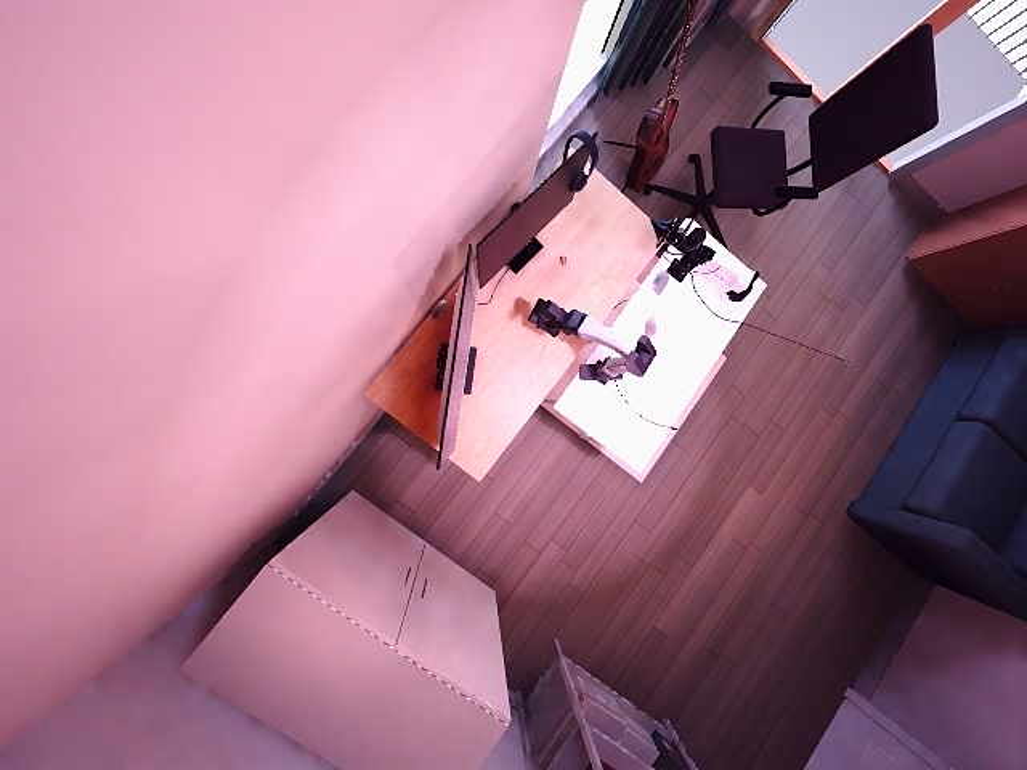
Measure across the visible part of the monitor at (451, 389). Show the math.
Physical size ≈ 60.4 cm
Edges: (440, 468), (471, 250)
Size in pixels = sqrt((471 - 440)^2 + (468 - 250)^2) = 220 px
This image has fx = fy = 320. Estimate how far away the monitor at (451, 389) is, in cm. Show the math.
Depth = focal length * physical size / size in pixels = 320 * 60.4 / 220 = 87.9 cm
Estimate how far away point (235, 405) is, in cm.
63.0
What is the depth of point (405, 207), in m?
0.666
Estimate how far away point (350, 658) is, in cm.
116.2
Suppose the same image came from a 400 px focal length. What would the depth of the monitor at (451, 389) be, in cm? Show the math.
Depth = focal length * physical size / size in pixels = 400 * 60.4 / 220 = 109.8 cm
